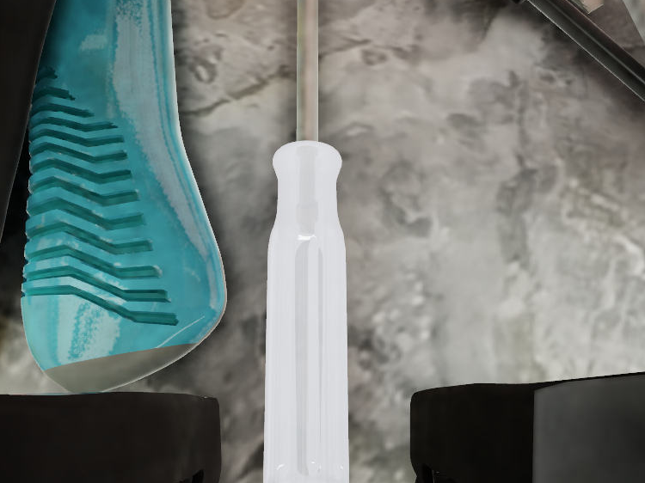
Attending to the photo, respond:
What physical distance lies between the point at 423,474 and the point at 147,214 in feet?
0.209

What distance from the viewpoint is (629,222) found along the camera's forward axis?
0.103m

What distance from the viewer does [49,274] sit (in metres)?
0.088

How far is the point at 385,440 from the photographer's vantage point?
0.313 ft

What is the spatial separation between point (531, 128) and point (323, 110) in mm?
48

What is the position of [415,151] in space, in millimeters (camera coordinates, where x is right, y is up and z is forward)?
(21, 20, 108)

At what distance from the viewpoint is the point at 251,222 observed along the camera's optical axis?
10.5 cm

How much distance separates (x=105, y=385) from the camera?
84 mm

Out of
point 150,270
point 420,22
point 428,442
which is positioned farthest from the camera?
point 420,22

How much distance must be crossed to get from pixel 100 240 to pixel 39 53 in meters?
0.044

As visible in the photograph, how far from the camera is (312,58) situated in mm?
104

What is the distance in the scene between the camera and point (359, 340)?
0.326 ft

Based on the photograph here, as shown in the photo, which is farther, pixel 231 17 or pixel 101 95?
pixel 231 17

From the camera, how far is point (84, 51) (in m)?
0.098

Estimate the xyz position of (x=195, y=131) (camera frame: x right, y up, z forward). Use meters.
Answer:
(-0.030, 0.026, 0.110)

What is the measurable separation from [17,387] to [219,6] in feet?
0.323

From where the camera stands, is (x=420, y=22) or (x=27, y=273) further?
(x=420, y=22)
